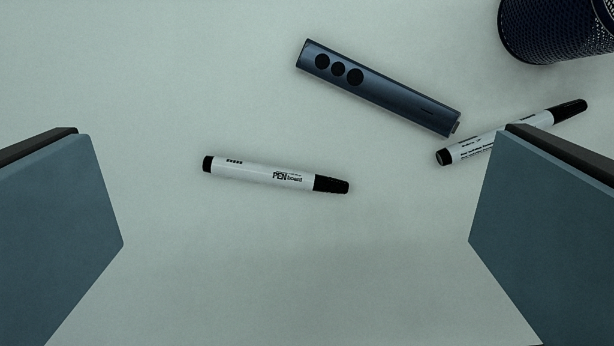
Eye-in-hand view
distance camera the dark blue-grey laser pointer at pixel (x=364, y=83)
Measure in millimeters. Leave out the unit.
273
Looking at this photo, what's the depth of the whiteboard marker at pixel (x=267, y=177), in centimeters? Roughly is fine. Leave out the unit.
29
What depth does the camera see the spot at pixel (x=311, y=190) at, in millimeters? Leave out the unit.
292
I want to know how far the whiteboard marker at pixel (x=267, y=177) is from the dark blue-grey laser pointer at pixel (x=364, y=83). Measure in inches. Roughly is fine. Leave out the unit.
5
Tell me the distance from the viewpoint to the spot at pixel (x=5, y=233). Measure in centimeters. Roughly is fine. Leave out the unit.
5
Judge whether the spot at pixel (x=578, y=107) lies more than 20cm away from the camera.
yes
